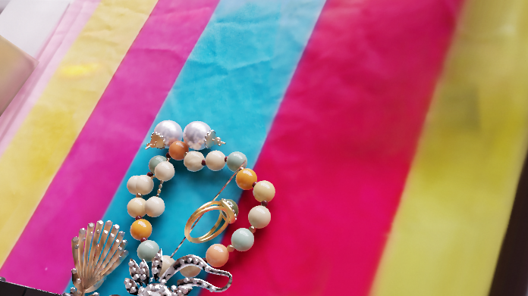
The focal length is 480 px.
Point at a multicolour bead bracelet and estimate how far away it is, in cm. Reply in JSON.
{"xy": [240, 236], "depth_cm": 19.8}
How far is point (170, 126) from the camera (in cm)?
23.4
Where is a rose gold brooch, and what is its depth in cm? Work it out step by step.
Pixel: (85, 274)
Opposite edges: (71, 243), (111, 272)
Size in the image = √((111 - 71)² + (272 - 243)²) = 49 px
Actual size ≈ 2.2 cm
Distance = focal length · actual size / size in the image = 480 · 2.2 / 49 = 21.6 cm
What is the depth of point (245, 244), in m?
0.20
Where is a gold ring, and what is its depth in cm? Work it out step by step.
Pixel: (224, 207)
Opposite edges: (186, 237), (234, 202)
Size in the image = √((234 - 186)² + (237 - 202)²) = 59 px
Actual size ≈ 2.5 cm
Distance = focal length · actual size / size in the image = 480 · 2.5 / 59 = 20.3 cm
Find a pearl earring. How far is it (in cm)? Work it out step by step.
Pixel: (162, 132)
Opposite edges: (163, 120), (163, 148)
Size in the image = 148 - 120 = 28 px
Actual size ≈ 1.4 cm
Distance = focal length · actual size / size in the image = 480 · 1.4 / 28 = 24.0 cm
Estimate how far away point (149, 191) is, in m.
0.23
